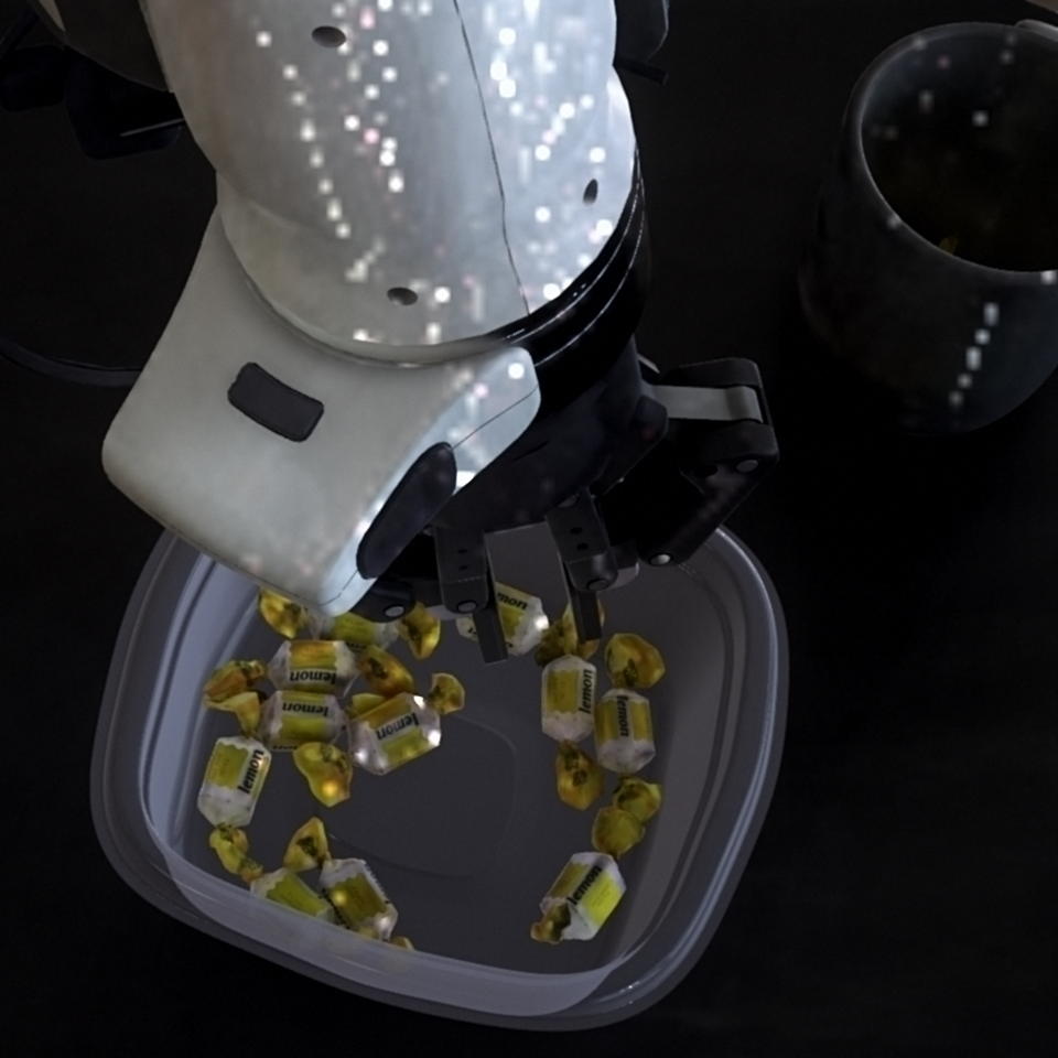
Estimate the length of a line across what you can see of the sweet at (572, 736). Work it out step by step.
Actual size ≈ 5.0 cm
Endpoints: (564, 639), (578, 808)
Size in the image = √((578 - 564)² + (808 - 639)²) = 170 px
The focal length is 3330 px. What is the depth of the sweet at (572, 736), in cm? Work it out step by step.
Depth = focal length × actual size / size in the image = 3330 × 5.0 / 170 = 97.9 cm
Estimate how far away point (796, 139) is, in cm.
105.8
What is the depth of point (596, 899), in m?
0.900
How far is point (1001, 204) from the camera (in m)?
1.001
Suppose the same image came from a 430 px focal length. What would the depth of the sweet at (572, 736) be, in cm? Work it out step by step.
Depth = focal length × actual size / size in the image = 430 × 5.0 / 170 = 12.6 cm
